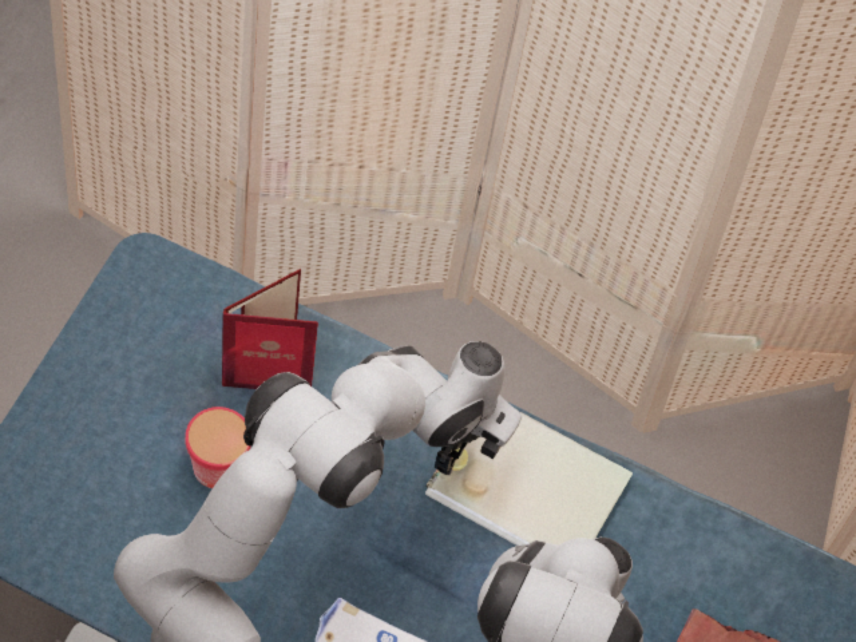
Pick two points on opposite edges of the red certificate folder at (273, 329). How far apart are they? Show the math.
True span ≈ 16.1 cm
Edges: (222, 329), (316, 329)
Span in the image = 316 - 222 = 94 px
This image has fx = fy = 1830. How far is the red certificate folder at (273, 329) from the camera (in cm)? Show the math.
Depth = focal length × true span / span in the image = 1830 × 16.1 / 94 = 313.4 cm
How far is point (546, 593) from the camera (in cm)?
233.3
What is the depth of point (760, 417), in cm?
419.6
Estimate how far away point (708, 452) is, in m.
4.135
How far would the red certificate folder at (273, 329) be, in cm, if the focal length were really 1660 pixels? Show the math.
Depth = focal length × true span / span in the image = 1660 × 16.1 / 94 = 284.3 cm
